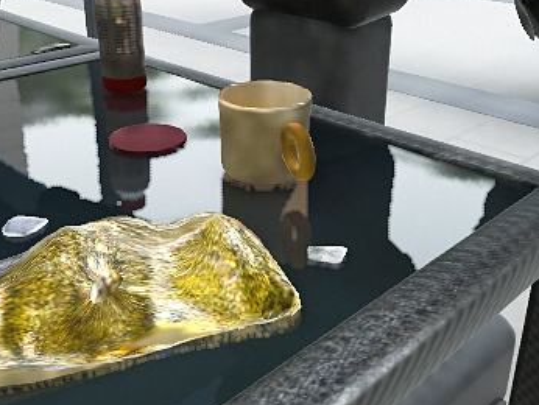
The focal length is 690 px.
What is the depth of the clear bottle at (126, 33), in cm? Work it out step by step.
True size ≈ 5.8 cm
Endpoints: (98, 35), (143, 32)
Apparent size = √((143 - 98)² + (35 - 32)²) = 45 px
Distance = focal length × true size / apparent size = 690 × 5.8 / 45 = 88.9 cm
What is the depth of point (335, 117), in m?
0.829
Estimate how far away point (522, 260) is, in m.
0.532
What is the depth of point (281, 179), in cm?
65.8
